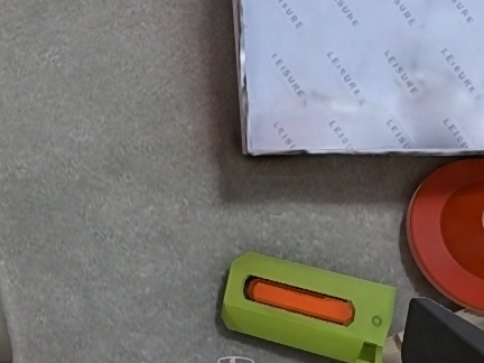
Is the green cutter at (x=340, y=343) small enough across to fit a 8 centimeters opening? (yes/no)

yes

